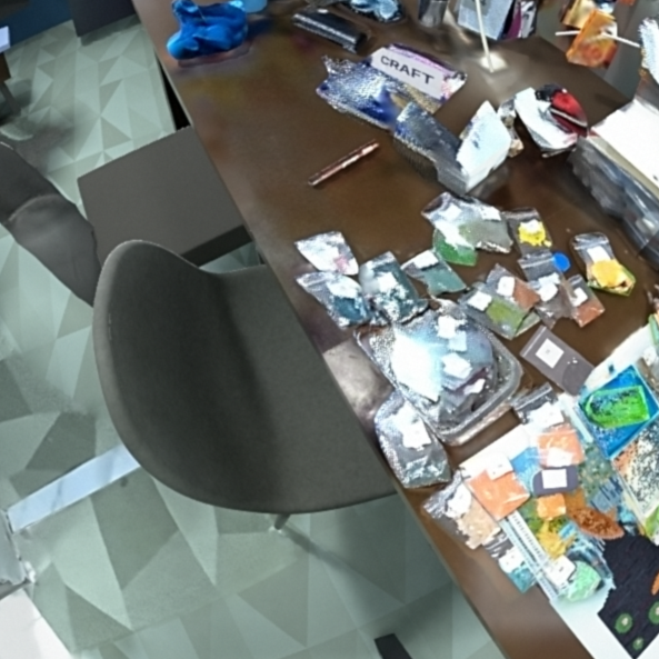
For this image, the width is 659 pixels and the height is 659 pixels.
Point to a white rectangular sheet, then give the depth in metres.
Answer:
(639, 648), 0.337 metres

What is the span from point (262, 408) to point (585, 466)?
1.710 ft

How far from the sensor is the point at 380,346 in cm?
49.0

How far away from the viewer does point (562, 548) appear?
40.0cm

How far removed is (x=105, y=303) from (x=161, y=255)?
7.19 inches

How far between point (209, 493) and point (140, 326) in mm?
236

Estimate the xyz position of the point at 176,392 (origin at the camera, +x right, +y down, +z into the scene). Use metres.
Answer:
(-0.226, 0.096, 0.650)

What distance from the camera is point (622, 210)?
21.98 inches

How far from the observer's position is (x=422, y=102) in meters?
0.69

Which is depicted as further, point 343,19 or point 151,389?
point 343,19

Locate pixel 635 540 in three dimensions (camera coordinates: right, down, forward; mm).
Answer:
(330, 248, 395)

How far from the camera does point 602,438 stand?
0.45 meters

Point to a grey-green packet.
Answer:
[493, 231]

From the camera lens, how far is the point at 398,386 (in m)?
0.47

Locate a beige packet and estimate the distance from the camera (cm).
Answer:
(466, 520), 41.6 cm

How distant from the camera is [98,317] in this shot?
481mm

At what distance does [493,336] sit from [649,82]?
1.591 feet

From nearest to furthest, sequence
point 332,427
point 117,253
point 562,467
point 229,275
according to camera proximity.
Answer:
point 562,467 → point 117,253 → point 332,427 → point 229,275

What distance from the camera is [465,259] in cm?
55.6

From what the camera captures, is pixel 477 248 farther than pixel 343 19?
No
